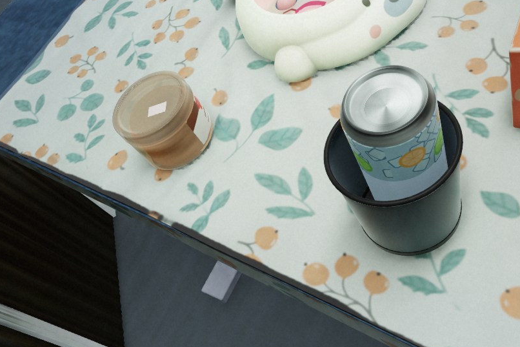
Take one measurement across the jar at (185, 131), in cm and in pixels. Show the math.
Physical size ~ 8.0 cm
Endpoints: (149, 163), (208, 113)
Size in pixels = sqrt((208 - 149)**2 + (163 - 113)**2) = 77 px
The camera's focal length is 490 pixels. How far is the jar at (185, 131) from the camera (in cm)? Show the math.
Depth = focal length * physical size / size in pixels = 490 * 8.0 / 77 = 50.9 cm
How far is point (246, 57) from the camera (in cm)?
57.2
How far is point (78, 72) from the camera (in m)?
0.69
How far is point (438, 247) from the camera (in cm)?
38.1
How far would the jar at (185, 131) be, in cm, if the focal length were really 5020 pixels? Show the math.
Depth = focal length * physical size / size in pixels = 5020 * 8.0 / 77 = 521.6 cm
